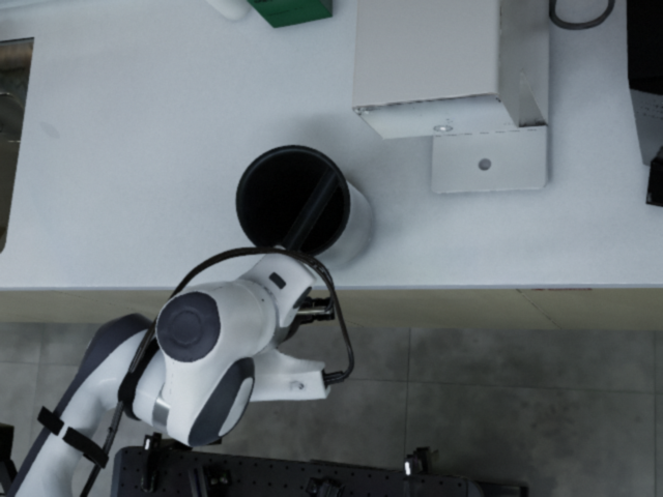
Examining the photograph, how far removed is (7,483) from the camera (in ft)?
4.699

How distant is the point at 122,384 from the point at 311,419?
1438 mm

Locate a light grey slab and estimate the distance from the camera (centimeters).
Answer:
[546, 166], 129.1 centimeters

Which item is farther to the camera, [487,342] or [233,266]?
[487,342]

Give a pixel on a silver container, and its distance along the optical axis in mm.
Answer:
(363, 222), 1356 mm

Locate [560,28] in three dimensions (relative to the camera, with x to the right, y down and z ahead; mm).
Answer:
(359, -345, 1352)

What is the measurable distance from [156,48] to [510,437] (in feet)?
4.000

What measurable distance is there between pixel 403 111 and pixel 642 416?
1271mm

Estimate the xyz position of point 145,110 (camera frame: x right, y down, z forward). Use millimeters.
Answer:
(-350, -260, 1624)

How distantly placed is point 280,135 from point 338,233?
306mm

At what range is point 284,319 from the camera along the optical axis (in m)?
0.964

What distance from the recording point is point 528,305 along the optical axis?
160.1 centimetres

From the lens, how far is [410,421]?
218.7 centimetres

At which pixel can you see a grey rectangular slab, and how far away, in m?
[450, 170], 1.346 m

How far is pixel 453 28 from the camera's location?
3.266ft

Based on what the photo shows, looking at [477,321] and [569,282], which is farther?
[477,321]

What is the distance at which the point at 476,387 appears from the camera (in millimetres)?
2143

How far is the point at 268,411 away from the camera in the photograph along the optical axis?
233.9 cm

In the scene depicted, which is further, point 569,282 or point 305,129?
point 305,129

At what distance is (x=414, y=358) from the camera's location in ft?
7.271
